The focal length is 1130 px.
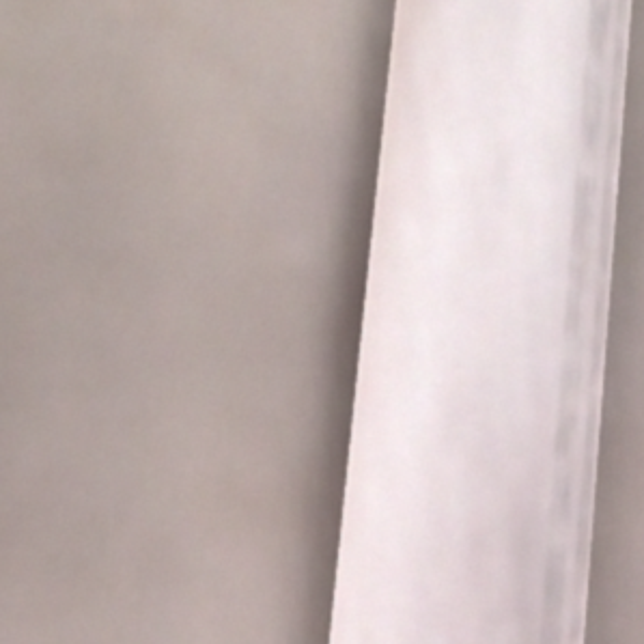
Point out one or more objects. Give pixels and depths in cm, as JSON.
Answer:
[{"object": "long white pipe", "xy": [459, 380], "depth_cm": 12.9}]

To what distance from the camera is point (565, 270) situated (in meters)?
0.13

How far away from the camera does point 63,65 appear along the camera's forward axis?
0.530ft

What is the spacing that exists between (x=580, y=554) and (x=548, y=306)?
0.03 metres

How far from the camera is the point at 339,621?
137mm

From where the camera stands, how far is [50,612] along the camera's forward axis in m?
0.16

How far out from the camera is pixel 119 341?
0.522ft

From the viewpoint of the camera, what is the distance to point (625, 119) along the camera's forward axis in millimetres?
163

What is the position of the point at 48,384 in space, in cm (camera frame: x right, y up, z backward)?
(-3.7, -0.8, -15.9)

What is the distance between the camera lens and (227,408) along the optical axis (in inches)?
6.25

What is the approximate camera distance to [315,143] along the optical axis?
16.2 centimetres

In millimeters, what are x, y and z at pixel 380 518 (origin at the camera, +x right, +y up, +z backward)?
(7, -23, -132)
